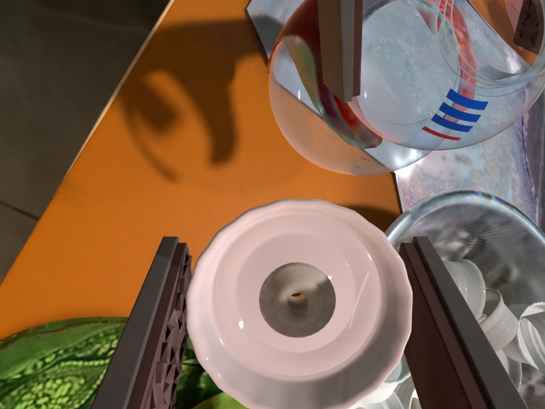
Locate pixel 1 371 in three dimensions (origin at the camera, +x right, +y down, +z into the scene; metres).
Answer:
(-0.111, 0.068, 0.170)

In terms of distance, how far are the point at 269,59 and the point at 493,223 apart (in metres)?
0.19

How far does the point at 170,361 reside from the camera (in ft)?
0.26

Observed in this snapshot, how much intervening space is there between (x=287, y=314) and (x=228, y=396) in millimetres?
119

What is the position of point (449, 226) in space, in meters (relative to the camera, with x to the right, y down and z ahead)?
(0.126, 0.016, 0.297)

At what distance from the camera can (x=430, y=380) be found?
0.08 metres

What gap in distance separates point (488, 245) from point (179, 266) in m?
0.29

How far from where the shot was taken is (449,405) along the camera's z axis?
0.223 feet

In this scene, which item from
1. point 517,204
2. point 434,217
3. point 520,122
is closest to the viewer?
point 434,217

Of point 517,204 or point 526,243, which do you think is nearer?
point 526,243

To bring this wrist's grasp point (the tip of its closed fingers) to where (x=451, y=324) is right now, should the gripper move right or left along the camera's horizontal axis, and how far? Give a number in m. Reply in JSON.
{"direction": "right", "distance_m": 0.026}

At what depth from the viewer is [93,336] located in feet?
0.63

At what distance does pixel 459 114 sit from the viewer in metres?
0.13

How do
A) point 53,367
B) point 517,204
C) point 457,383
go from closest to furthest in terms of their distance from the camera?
point 457,383 → point 53,367 → point 517,204

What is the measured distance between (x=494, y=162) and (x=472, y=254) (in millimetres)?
109

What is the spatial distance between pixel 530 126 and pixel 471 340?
1.456 feet

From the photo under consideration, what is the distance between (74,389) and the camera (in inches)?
7.14

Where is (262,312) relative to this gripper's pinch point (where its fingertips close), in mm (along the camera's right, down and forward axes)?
(-8, 8, -6)

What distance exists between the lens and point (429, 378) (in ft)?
0.25

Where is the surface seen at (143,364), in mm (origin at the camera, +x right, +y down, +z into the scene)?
(-21, 26, 67)

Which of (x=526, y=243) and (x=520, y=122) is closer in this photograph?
(x=526, y=243)

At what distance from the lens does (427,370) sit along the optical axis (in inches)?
3.05

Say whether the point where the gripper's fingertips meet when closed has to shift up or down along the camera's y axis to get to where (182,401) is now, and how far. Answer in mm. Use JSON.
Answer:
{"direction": "down", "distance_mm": 79}

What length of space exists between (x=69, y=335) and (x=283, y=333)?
13.4 cm

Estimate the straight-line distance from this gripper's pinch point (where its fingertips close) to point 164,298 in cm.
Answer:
3.3

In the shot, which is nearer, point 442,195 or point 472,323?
point 472,323

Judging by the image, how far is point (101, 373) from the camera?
0.618 ft
